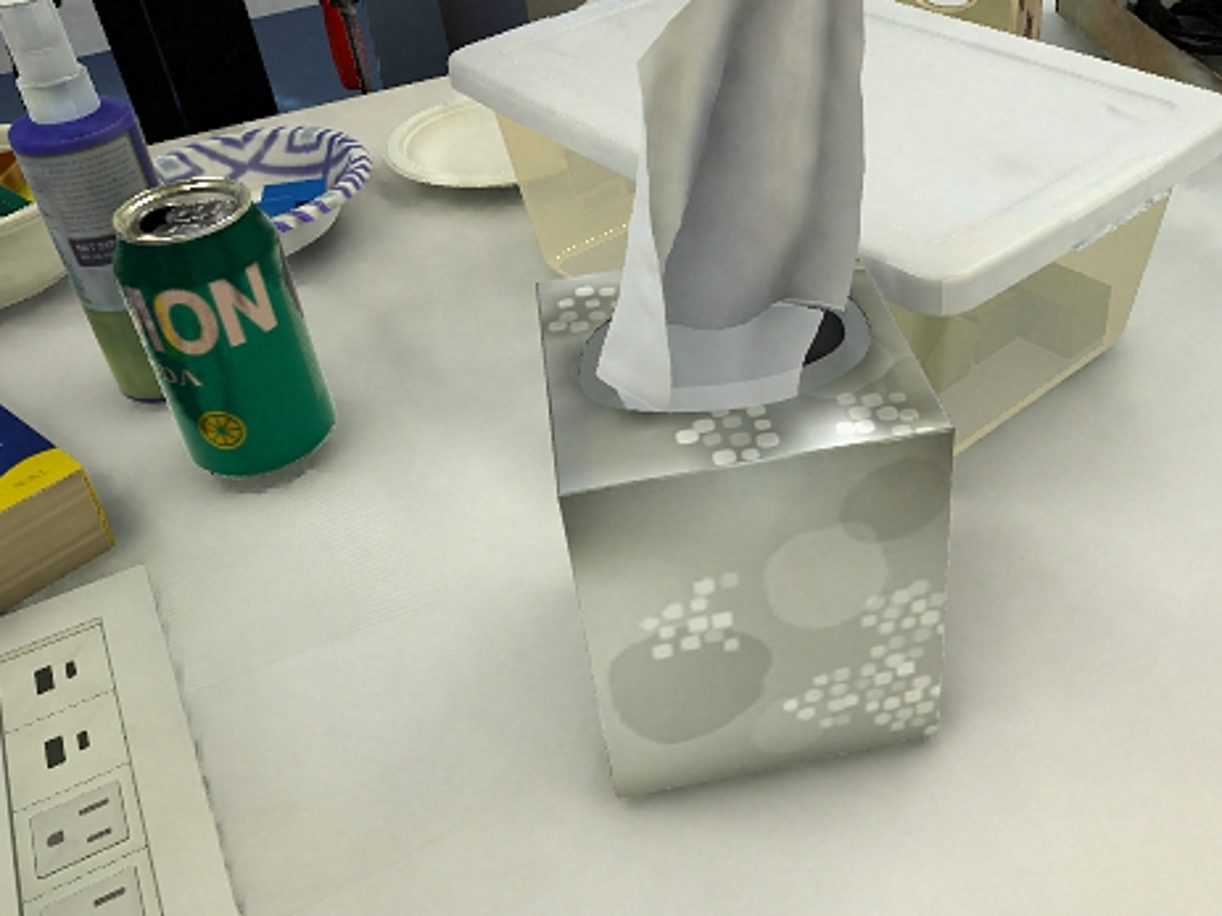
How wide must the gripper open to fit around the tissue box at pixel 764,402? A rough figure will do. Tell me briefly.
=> Looks like 0.11 metres.
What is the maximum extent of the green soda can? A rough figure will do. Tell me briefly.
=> close to 0.13 metres
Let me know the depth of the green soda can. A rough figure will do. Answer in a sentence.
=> The depth is 0.48 metres.
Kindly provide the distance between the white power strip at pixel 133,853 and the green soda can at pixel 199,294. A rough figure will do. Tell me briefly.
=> Best guess: 0.21 metres.
